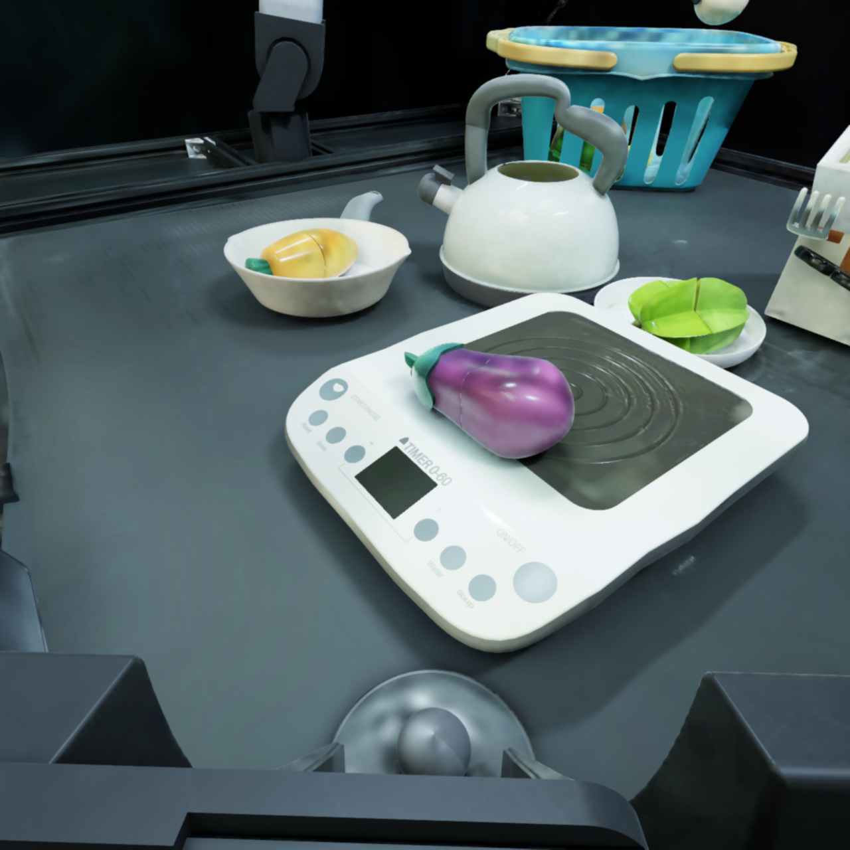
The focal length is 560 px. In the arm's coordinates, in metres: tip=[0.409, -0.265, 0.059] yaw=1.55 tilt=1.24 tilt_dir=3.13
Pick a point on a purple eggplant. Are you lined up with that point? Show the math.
Purple eggplant: at (515, 398)
Going straight down, the gripper lands at: (422, 769)
Offset right in the image ≈ 0.029 m
Offset up in the image ≈ 0.099 m
Image right, in the arm's axes = (cos(yaw), sin(yaw)) = (cos(1.55), sin(1.55)) = (0.021, 1.000)
Image up, in the arm's axes = (-sin(yaw), cos(yaw)) = (-1.000, 0.021)
Move = offset right · image right + offset up · image up = 0.029 · (0.021, 1.000) + 0.099 · (-1.000, 0.021) = (-0.098, 0.031) m
Target = tip + move = (0.409, -0.265) + (-0.098, 0.031) = (0.311, -0.234) m
Distance to move = √((-0.098)² + 0.031²) = 0.103 m
Lined up (within 0.02 m)? 0.103 ≥ 0.02, so no
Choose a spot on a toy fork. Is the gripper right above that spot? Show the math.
Toy fork: at (812, 234)
Going straight down, the gripper lands at: (422, 769)
Offset right in the image ≈ 0.205 m
Offset up in the image ≈ 0.253 m
Image right, in the arm's axes = (cos(yaw), sin(yaw)) = (cos(1.55), sin(1.55)) = (0.021, 1.000)
Image up, in the arm's axes = (-sin(yaw), cos(yaw)) = (-1.000, 0.021)
Move = offset right · image right + offset up · image up = 0.205 · (0.021, 1.000) + 0.253 · (-1.000, 0.021) = (-0.249, 0.210) m
Target = tip + move = (0.409, -0.265) + (-0.249, 0.210) = (0.160, -0.055) m
Distance to move = √((-0.249)² + 0.210²) = 0.326 m
Lined up (within 0.02 m)? 0.326 ≥ 0.02, so no
